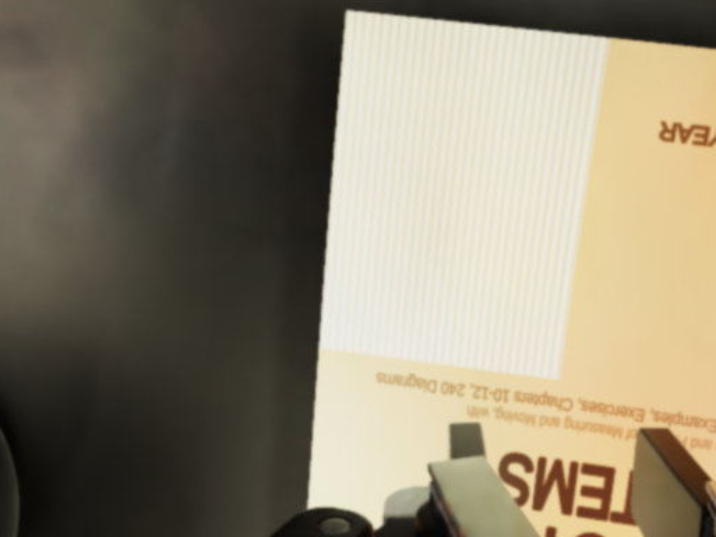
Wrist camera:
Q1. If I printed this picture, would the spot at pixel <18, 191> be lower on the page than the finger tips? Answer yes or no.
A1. no

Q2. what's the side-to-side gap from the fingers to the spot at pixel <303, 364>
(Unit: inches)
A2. 3.2 to the left

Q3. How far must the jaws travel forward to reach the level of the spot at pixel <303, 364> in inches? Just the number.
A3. 6.0

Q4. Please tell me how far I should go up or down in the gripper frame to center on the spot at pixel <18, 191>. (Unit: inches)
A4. 2.0 up

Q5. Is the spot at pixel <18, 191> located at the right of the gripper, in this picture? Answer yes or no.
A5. no

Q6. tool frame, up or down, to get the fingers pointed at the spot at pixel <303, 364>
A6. down

